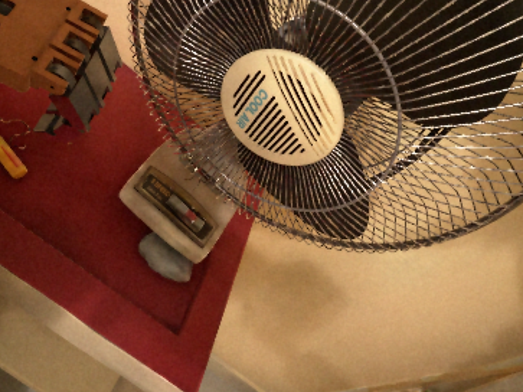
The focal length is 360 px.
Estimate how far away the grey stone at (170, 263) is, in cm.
54.0
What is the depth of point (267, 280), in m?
1.00
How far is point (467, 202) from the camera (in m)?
0.71
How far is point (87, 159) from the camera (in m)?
0.57
